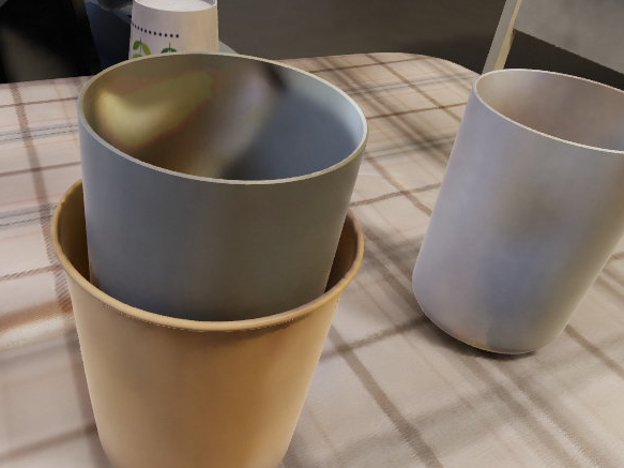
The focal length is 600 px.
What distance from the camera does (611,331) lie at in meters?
0.301

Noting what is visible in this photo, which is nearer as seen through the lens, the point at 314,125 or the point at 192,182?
the point at 192,182

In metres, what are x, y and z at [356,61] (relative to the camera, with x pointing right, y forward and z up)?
(0.039, 0.562, 0.157)

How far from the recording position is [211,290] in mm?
139

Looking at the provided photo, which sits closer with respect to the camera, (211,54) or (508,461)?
(211,54)

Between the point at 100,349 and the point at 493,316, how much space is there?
16.4cm

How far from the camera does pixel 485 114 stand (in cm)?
22.8

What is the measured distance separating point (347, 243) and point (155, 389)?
0.229 ft

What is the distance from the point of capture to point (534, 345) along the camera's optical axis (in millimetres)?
267

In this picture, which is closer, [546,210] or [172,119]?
[172,119]

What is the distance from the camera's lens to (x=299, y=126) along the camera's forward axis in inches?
7.23

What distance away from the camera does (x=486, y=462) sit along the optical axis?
22.8 centimetres

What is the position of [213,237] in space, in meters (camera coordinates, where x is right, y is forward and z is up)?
(-0.022, 0.129, -0.001)

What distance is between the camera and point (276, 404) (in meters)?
0.172

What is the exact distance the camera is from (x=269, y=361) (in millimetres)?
155

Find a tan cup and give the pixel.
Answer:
(171, 428)

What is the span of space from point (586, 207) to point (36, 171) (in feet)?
0.922
